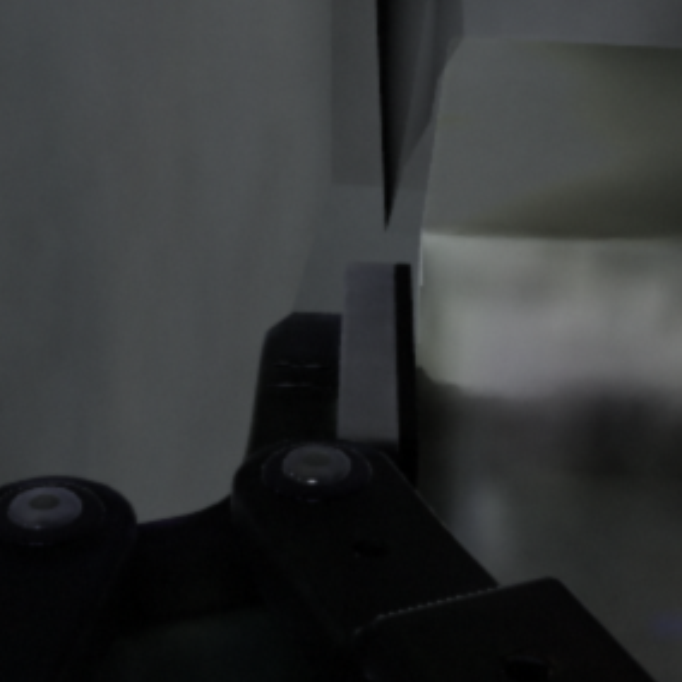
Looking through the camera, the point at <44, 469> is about 7 in away.
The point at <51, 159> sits 6 in from the camera.
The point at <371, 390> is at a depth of 5 in.
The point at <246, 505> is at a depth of 4 in.
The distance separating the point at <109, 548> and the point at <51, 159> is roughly 3 in.
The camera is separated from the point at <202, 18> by 9 in.
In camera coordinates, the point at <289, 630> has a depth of 4 in.
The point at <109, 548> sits 4 in from the camera.
